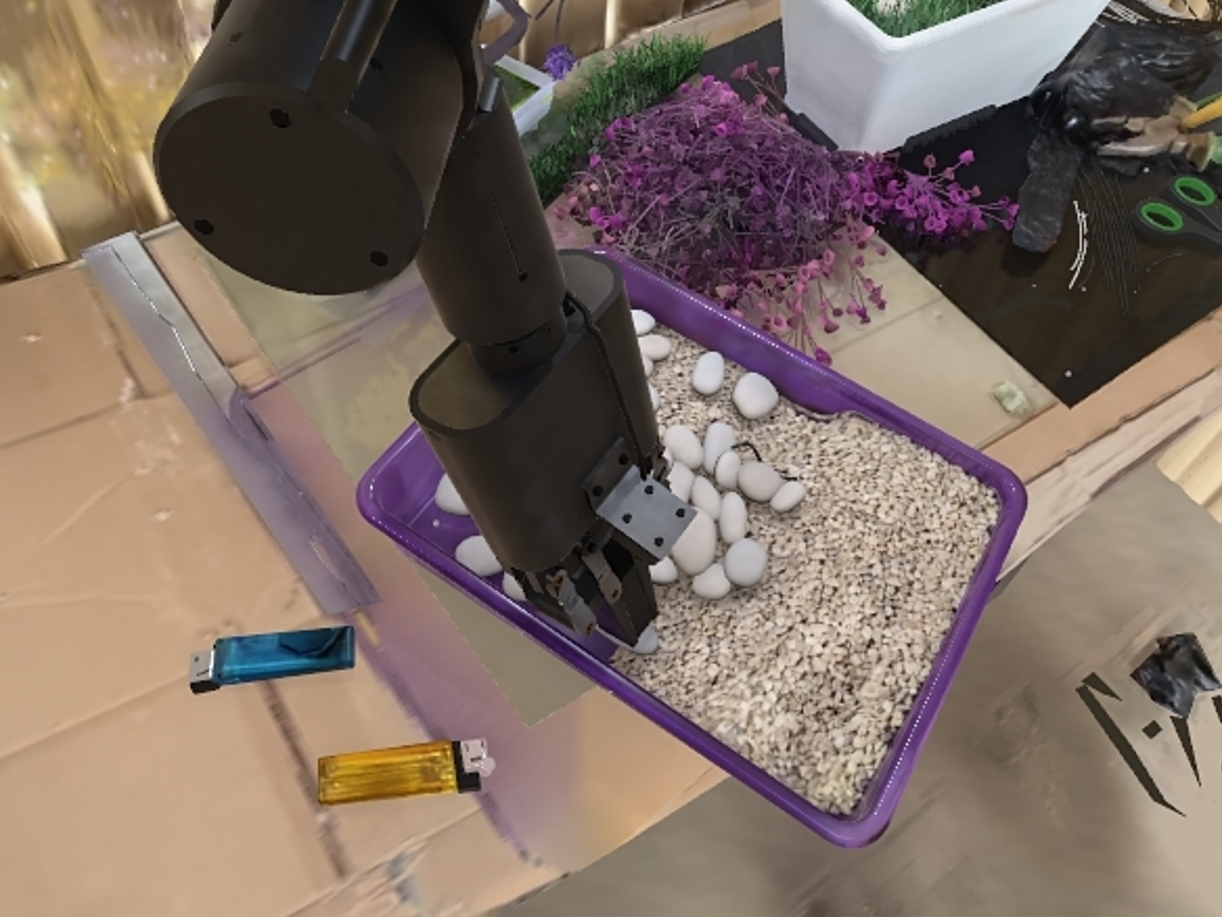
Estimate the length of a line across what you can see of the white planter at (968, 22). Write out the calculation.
True size ≈ 23.6 cm
Endpoints: (784, 44), (1104, 7)
Size in pixels = sqrt((1104 - 784)^2 + (44 - 7)^2) = 322 px
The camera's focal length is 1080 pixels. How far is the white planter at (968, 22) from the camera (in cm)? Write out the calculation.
Depth = focal length * true size / size in pixels = 1080 * 23.6 / 322 = 79.2 cm
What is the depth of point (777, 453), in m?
0.622
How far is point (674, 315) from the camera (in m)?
0.660
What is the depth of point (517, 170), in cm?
33.2
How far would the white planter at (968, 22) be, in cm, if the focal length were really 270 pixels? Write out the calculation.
Depth = focal length * true size / size in pixels = 270 * 23.6 / 322 = 19.8 cm
